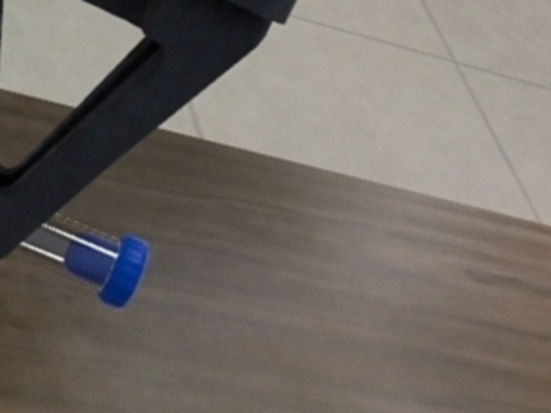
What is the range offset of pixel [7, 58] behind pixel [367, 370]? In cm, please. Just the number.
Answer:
147.7
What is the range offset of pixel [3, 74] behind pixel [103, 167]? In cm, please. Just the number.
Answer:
187.3
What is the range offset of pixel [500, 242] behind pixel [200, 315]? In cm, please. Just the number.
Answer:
17.6
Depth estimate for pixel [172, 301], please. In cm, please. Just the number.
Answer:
72.9
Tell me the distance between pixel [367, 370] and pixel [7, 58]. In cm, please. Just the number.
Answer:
155.9
